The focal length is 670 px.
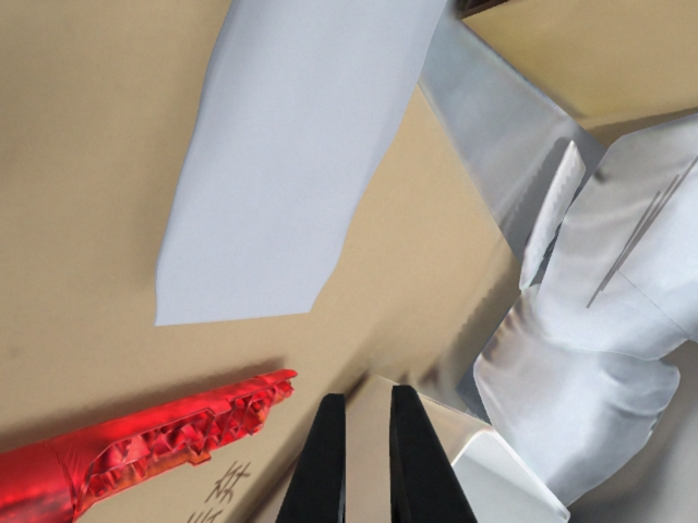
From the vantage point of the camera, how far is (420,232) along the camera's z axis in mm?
352

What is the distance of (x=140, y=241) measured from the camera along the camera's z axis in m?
0.229

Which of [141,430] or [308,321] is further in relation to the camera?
[308,321]

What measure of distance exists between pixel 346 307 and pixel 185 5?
17.5 centimetres

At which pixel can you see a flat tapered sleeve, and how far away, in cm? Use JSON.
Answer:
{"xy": [287, 111], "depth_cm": 19.6}

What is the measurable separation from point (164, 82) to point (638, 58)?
0.800 ft

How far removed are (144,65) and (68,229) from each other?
0.055 m

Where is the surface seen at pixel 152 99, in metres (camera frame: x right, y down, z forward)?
(-0.060, -0.050, 0.207)

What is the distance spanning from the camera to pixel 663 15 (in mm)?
295

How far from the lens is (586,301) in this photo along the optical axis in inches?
16.13

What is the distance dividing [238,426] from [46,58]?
0.175 meters

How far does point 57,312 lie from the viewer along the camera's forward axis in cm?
21.9

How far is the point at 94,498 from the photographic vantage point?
251mm

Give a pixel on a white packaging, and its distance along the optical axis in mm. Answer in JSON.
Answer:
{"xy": [687, 234], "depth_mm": 425}

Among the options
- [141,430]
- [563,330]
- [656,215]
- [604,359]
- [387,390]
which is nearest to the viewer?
[141,430]

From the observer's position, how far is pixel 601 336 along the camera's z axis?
442 millimetres

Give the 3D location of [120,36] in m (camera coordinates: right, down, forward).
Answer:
(-0.065, -0.064, 0.191)

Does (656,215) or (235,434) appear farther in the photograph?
(656,215)

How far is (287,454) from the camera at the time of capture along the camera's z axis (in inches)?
14.29
